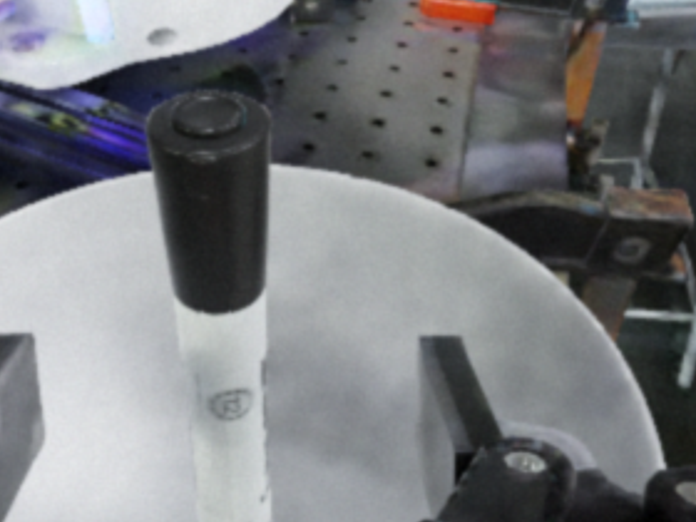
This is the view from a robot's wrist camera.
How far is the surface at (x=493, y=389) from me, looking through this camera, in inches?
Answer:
It's about 8.7 inches away.
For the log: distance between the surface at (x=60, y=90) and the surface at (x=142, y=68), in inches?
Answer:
About 3.0 inches apart.
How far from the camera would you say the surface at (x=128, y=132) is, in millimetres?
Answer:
Somewhere near 311 millimetres.
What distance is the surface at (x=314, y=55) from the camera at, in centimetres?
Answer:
That's 40.7 centimetres.
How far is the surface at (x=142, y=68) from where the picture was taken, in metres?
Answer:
It's roughly 0.391 metres from the lens.
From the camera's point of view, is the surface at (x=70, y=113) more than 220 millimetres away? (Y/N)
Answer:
Y
